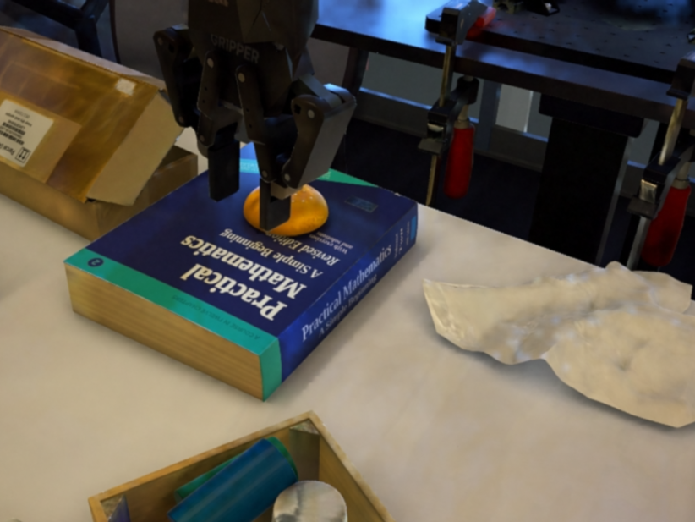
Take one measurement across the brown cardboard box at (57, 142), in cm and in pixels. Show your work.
Actual span: about 15.7 cm
Opposite edges: (24, 206), (103, 58)
Span in the image = sqrt((103 - 24)^2 + (206 - 58)^2) = 168 px
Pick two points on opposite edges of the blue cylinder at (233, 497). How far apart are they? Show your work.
Actual span: about 3.0 cm
Opposite edges: (215, 474), (252, 521)
Span in the image = sqrt((252 - 215)^2 + (521 - 474)^2) = 60 px
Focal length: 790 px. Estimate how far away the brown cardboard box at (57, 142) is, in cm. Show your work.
Distance = focal length * actual span / span in the image = 790 * 15.7 / 168 = 73.8 cm
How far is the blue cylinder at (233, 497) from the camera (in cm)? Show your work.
Distance = focal length * actual span / span in the image = 790 * 3.0 / 60 = 39.5 cm
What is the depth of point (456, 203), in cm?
225.8
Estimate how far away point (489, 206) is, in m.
2.250
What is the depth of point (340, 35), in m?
0.753
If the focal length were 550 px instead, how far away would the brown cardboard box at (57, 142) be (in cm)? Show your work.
Distance = focal length * actual span / span in the image = 550 * 15.7 / 168 = 51.4 cm
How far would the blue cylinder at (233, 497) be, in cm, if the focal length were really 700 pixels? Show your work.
Distance = focal length * actual span / span in the image = 700 * 3.0 / 60 = 35.0 cm
